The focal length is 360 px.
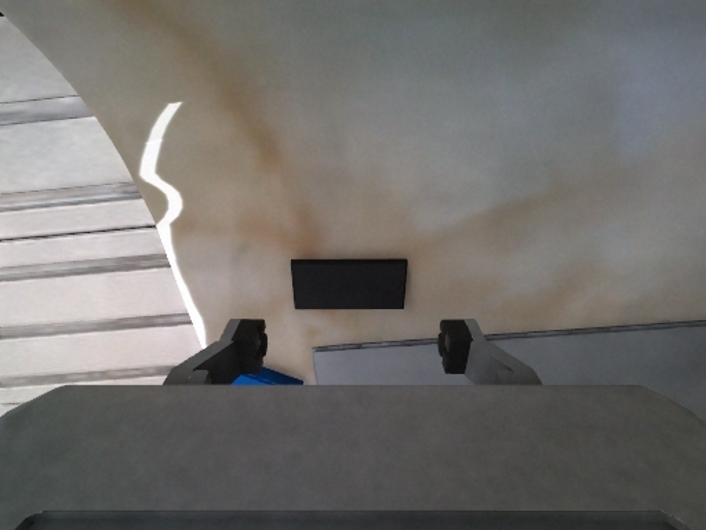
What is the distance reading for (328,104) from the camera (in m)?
0.155

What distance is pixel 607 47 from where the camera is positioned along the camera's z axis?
146mm

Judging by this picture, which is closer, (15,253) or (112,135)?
(112,135)

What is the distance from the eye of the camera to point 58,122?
166 mm

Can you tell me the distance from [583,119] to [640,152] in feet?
0.118

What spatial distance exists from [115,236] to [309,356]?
130mm

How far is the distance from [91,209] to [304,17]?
144mm

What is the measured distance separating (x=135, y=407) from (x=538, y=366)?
22.6 cm

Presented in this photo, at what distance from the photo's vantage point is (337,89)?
5.93 inches

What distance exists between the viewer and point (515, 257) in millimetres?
200

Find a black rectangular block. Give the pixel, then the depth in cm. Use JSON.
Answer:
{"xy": [359, 287], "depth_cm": 20.3}

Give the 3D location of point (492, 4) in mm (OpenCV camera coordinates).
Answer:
(49, -92, 127)

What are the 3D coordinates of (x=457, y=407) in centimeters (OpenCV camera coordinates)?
(3.0, 4.1, 10.4)

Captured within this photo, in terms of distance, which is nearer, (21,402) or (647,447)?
(647,447)

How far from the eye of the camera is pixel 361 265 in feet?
0.645

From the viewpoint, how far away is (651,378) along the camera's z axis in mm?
241

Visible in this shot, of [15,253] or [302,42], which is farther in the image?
[15,253]

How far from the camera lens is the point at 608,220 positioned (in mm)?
190
